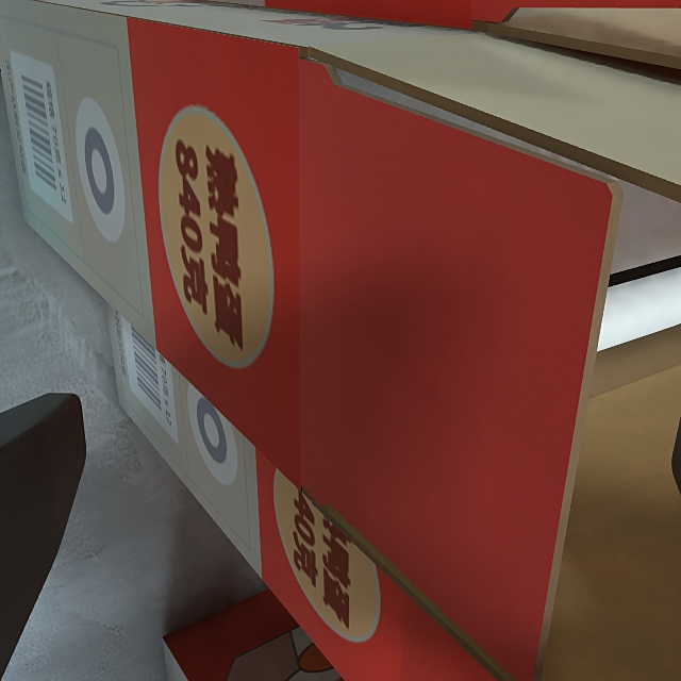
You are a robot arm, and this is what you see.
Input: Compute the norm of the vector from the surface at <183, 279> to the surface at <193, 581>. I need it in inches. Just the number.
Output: 12.0
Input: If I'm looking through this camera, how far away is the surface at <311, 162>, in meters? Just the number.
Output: 0.130
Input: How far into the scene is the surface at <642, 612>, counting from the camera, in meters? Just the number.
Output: 0.131
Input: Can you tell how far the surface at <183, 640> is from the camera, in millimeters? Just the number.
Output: 450
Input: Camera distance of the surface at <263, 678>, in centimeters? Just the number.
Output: 42.6
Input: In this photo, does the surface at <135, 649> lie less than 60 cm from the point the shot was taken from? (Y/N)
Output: Y
